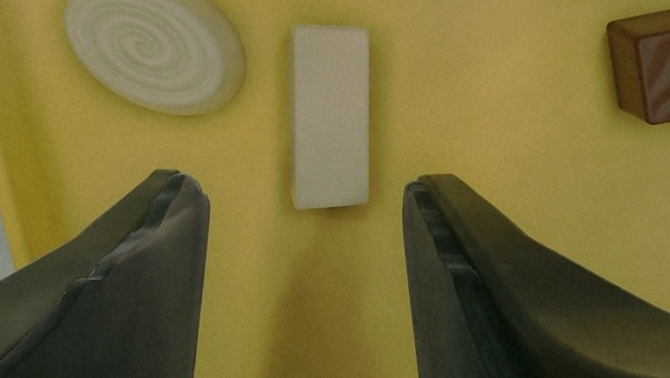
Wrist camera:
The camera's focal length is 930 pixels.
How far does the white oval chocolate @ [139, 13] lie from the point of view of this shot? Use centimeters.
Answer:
18.2 centimeters
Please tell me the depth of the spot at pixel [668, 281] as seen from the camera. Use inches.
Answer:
8.2 inches
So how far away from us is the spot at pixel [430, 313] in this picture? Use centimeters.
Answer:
12.6 centimeters
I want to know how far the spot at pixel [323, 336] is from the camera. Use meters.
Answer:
0.209 meters
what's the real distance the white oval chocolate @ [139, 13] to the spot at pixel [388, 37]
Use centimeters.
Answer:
5.2 centimeters
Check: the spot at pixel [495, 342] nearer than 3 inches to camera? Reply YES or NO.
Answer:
NO
